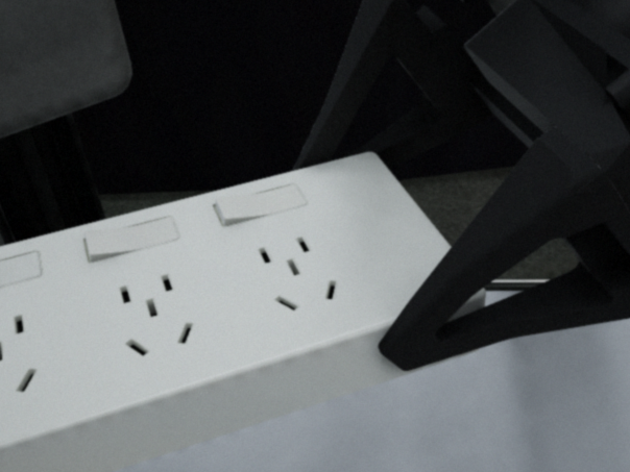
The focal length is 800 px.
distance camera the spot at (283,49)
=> about 1484 millimeters
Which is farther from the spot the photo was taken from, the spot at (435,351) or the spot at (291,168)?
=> the spot at (291,168)
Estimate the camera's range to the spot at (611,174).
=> about 185 millimeters
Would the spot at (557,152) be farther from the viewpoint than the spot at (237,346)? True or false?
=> false
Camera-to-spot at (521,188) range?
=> about 197 millimeters
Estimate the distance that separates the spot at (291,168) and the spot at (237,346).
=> about 1456 millimeters
